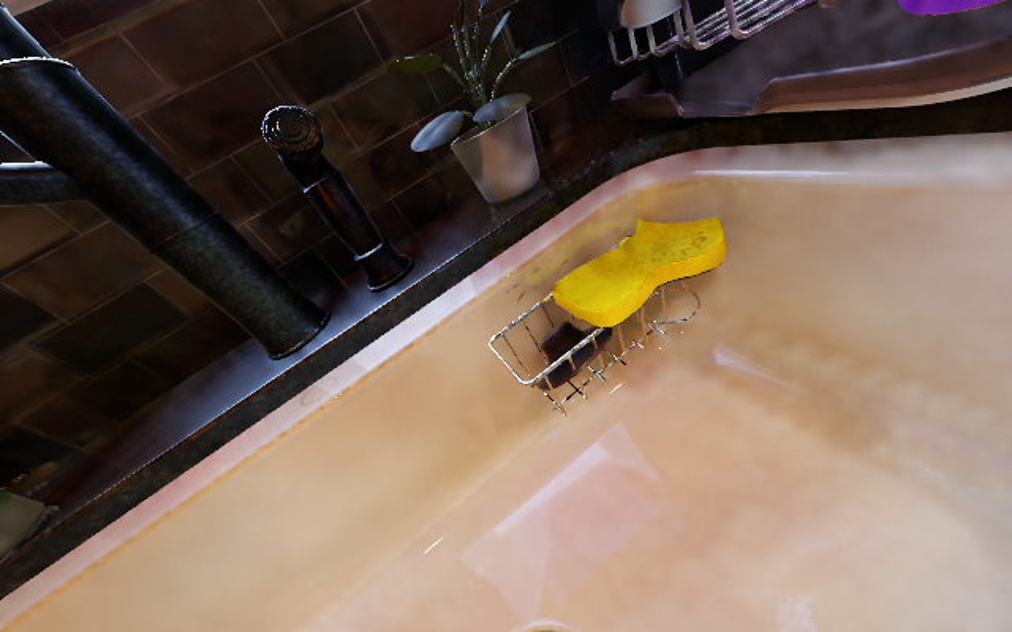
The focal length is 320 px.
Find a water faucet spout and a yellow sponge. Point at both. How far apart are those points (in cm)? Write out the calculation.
Water faucet spout: at (43, 177), depth ≈ 17.3 cm
Yellow sponge: at (704, 240), depth ≈ 23.0 cm
Offset across the image ≈ 39.2 cm
Depth offset = 23.0 - 17.3 = 5.7 cm
Straight-line distance = sqrt(offset across the image^2 + depth offset^2) = sqrt(39.2^2 + 5.7^2) = 39.6 cm
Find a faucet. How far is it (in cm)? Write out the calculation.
Pixel: (176, 217)
Opposite edges: (113, 222), (166, 161)
Size in the image = sqrt((166 - 113)^2 + (222 - 161)^2) = 81 px
Actual size ≈ 4.8 cm
Depth = focal length * actual size / size in the image = 320 * 4.8 / 81 = 19.0 cm
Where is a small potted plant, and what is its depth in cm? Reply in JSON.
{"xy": [484, 158], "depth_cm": 28.4}
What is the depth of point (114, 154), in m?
0.18
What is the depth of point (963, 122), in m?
0.15
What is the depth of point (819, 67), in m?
0.21
